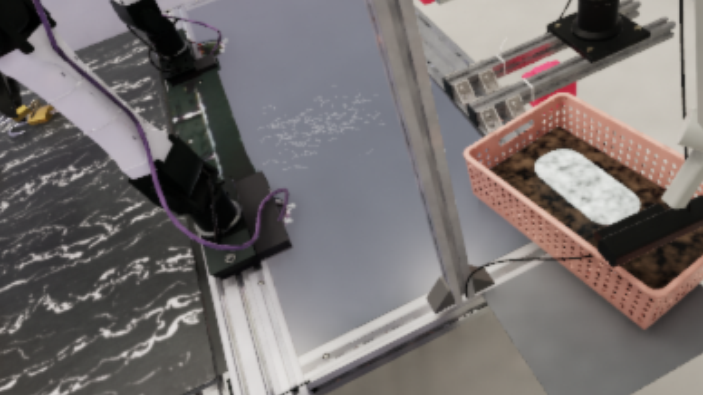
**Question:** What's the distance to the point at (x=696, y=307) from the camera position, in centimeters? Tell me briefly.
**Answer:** 57.9 cm from the camera.

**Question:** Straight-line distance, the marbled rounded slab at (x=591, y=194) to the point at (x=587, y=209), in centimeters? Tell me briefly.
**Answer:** Roughly 2.7 cm.

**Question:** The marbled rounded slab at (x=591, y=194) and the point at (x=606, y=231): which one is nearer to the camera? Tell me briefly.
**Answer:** The point at (x=606, y=231), by the look of it.

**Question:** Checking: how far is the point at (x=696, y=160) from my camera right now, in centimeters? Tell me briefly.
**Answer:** 47.2 cm from the camera.

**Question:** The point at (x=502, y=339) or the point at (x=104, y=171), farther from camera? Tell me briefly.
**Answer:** The point at (x=502, y=339), it's more distant.

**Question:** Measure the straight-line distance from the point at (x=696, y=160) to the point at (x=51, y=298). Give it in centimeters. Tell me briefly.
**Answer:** roughly 92.4 cm

